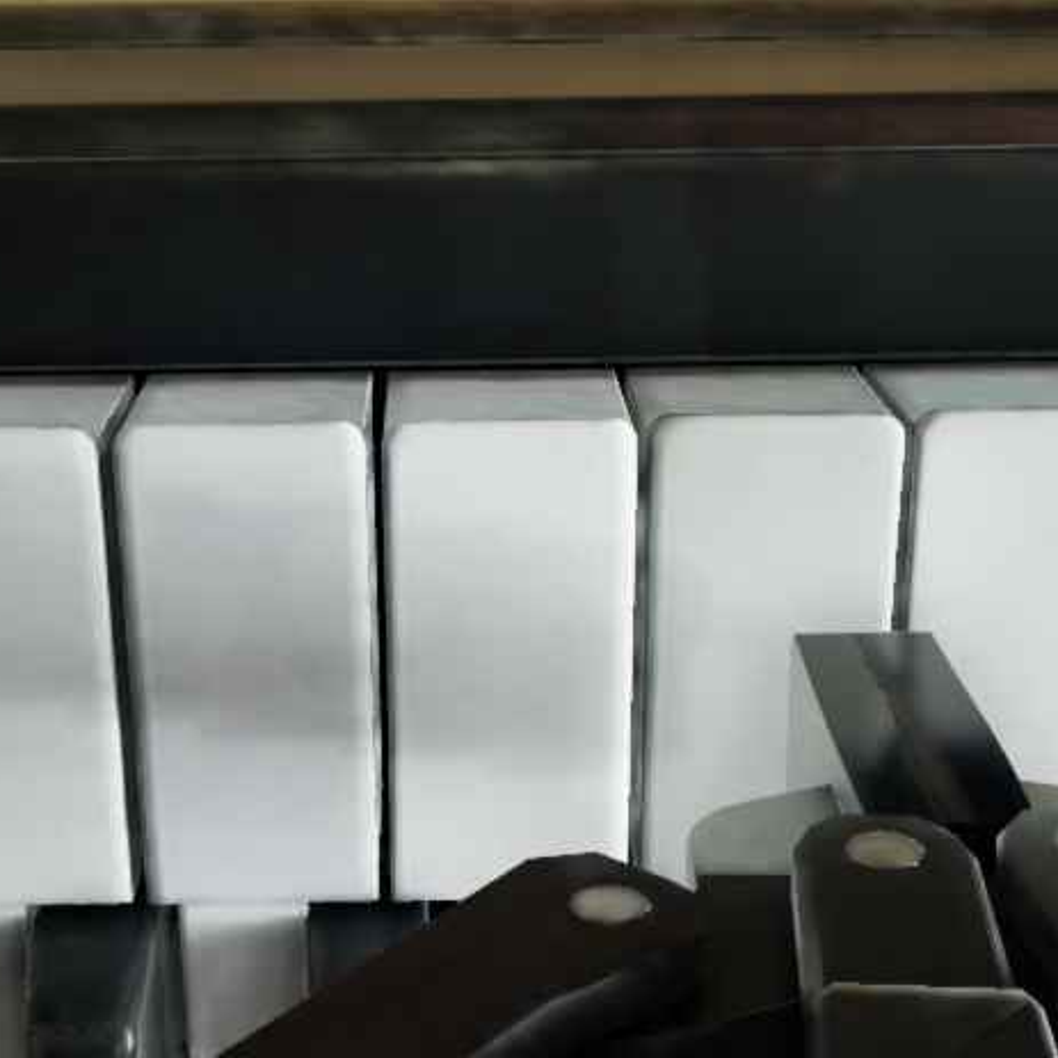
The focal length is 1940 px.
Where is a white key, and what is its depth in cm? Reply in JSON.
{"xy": [252, 725], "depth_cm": 18.0}
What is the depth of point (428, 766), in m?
0.182
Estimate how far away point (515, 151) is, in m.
0.185
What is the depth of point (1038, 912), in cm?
11.8
